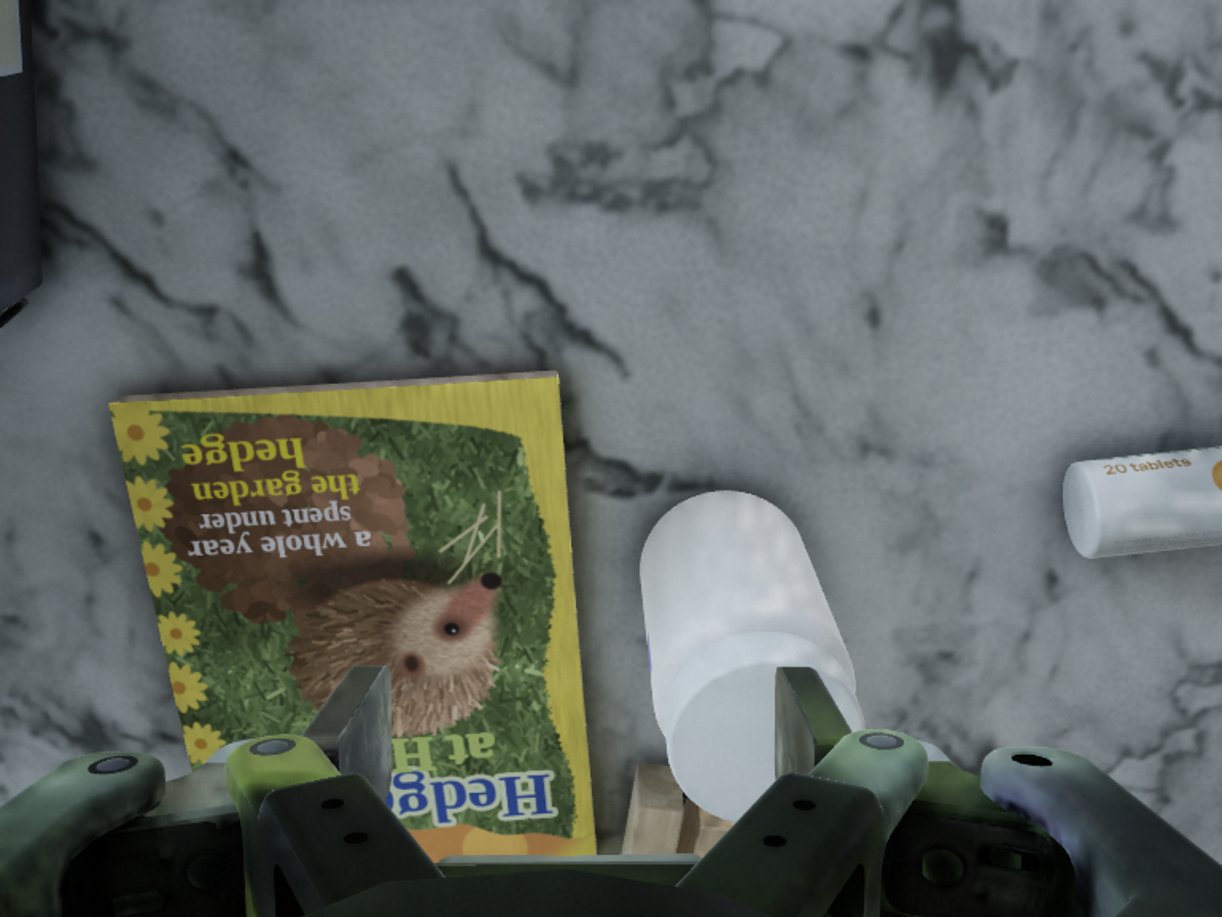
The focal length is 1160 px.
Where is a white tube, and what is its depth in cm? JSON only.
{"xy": [1167, 513], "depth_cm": 32.9}
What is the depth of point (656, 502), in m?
0.355
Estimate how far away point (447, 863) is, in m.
0.127
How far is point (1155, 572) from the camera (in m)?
0.369
